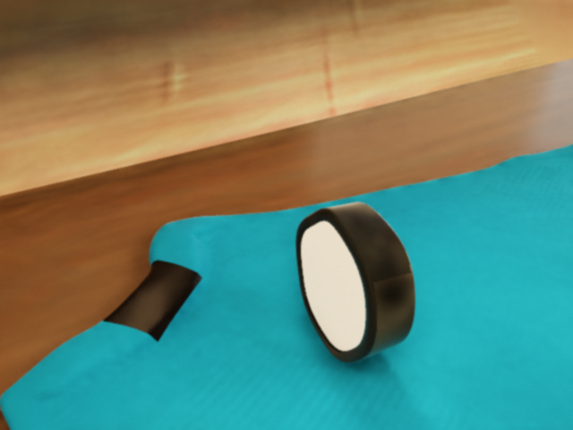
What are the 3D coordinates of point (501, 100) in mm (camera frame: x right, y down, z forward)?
(121, -64, 331)

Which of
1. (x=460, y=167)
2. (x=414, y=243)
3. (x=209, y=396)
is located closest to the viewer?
(x=209, y=396)

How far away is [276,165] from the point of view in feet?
0.870

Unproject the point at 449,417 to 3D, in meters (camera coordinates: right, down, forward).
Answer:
(0.040, 0.049, 0.143)

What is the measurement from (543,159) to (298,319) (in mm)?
150

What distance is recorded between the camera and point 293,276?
0.191 metres

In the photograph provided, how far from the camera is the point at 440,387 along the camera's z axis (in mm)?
151

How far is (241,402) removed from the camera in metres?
0.147

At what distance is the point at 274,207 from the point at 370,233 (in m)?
0.096

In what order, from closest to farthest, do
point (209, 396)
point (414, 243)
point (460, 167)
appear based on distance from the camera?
1. point (209, 396)
2. point (414, 243)
3. point (460, 167)

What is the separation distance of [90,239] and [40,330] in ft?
0.157

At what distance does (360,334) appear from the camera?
0.143m

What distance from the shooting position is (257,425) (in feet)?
0.464

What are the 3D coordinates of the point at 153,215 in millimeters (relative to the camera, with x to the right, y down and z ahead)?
(-52, 0, 229)

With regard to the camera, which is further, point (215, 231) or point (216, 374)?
point (215, 231)

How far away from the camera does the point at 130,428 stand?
14.1 centimetres

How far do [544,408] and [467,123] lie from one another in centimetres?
18.8

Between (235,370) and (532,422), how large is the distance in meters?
0.075

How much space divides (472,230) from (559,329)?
0.053 m

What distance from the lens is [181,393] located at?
0.150m

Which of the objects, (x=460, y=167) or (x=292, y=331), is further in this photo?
(x=460, y=167)

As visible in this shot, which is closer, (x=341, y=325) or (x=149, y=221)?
(x=341, y=325)

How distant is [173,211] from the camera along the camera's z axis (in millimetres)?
231
